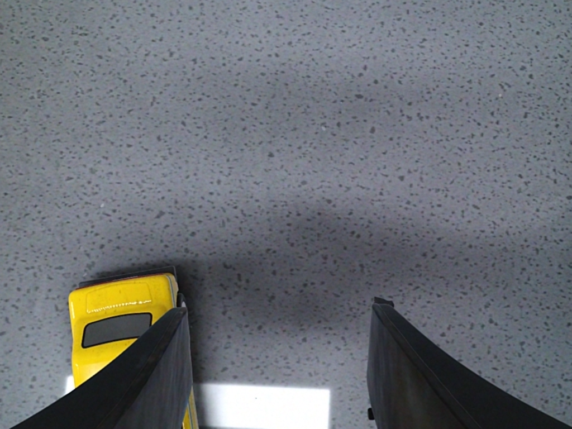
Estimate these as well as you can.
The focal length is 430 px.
depth of the spot at column 206, row 152
Answer in cm.

Looks like 20.8 cm.

closer to camera: the spot at column 318, row 161 or the spot at column 163, row 396?

The spot at column 163, row 396 is closer.

distance camera the spot at column 225, row 346
Answer in cm.

About 19.8 cm.

how far away is the spot at column 125, row 52 from the camera in this shot
Answer in cm.

The spot at column 125, row 52 sits about 21.2 cm away.

